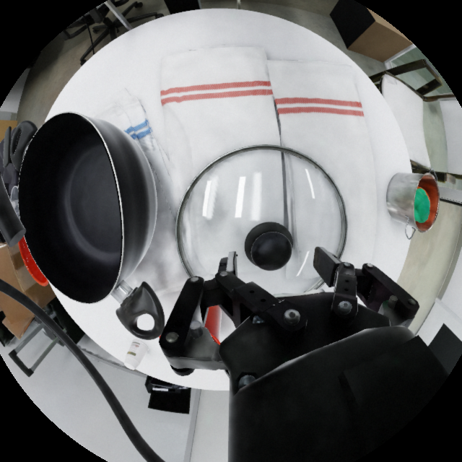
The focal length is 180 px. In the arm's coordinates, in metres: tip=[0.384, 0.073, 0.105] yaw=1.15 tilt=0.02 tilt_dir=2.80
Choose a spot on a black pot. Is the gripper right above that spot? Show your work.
Black pot: pixel (70, 188)
Where the gripper would land: (271, 248)
Gap right in the picture: about -0.331 m
Gap up in the picture: about 0.096 m
Picture right, in the arm's axes = (cos(yaw), sin(yaw)) = (cos(1.15), sin(1.15)) = (0.408, 0.913)
Picture up, in the arm's axes = (-sin(yaw), cos(yaw)) = (-0.913, 0.408)
Move = gap right * picture right + gap up * picture up = -0.331 * (0.408, 0.913) + 0.096 * (-0.913, 0.408) = (-0.223, -0.263) m
New position = tip + move = (0.384, 0.073) + (-0.223, -0.263) = (0.161, -0.190) m
Length of the move = sqrt((-0.223)^2 + (-0.263)^2) = 0.345 m
Lined up (within 0.02 m)? 0.345 >= 0.02, so no
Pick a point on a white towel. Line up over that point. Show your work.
White towel: pixel (236, 104)
Where the gripper would land: (271, 248)
Gap right in the picture: about -0.028 m
Gap up in the picture: about 0.171 m
Picture right, in the arm's axes = (cos(yaw), sin(yaw)) = (cos(1.15), sin(1.15)) = (0.408, 0.913)
Picture up, in the arm's axes = (-sin(yaw), cos(yaw)) = (-0.913, 0.408)
Move = gap right * picture right + gap up * picture up = -0.028 * (0.408, 0.913) + 0.171 * (-0.913, 0.408) = (-0.168, 0.044) m
New position = tip + move = (0.384, 0.073) + (-0.168, 0.044) = (0.216, 0.117) m
Length of the move = sqrt((-0.168)^2 + 0.044^2) = 0.174 m
Lined up before the move (within 0.02 m)? 0.174 >= 0.02, so no
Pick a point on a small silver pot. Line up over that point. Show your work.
Small silver pot: pixel (400, 182)
Where the gripper would land: (271, 248)
Gap right in the picture: about 0.224 m
Gap up in the picture: about 0.076 m
Picture right, in the arm's axes = (cos(yaw), sin(yaw)) = (cos(1.15), sin(1.15)) = (0.408, 0.913)
Picture up, in the arm's axes = (-sin(yaw), cos(yaw)) = (-0.913, 0.408)
Move = gap right * picture right + gap up * picture up = 0.224 * (0.408, 0.913) + 0.076 * (-0.913, 0.408) = (0.022, 0.236) m
New position = tip + move = (0.384, 0.073) + (0.022, 0.236) = (0.406, 0.309) m
Length of the move = sqrt(0.022^2 + 0.236^2) = 0.237 m
Lined up before the move (within 0.02 m)? 0.237 >= 0.02, so no
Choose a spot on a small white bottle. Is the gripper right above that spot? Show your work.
Small white bottle: pixel (131, 359)
Where the gripper would land: (271, 248)
Gap right in the picture: about -0.270 m
Gap up in the picture: about -0.260 m
Picture right, in the arm's axes = (cos(yaw), sin(yaw)) = (cos(1.15), sin(1.15)) = (0.408, 0.913)
Picture up, in the arm's axes = (-sin(yaw), cos(yaw)) = (-0.913, 0.408)
Move = gap right * picture right + gap up * picture up = -0.270 * (0.408, 0.913) + (-0.260) * (-0.913, 0.408) = (0.127, -0.353) m
New position = tip + move = (0.384, 0.073) + (0.127, -0.353) = (0.511, -0.280) m
Length of the move = sqrt(0.127^2 + (-0.353)^2) = 0.375 m
Lined up (within 0.02 m)? 0.375 >= 0.02, so no
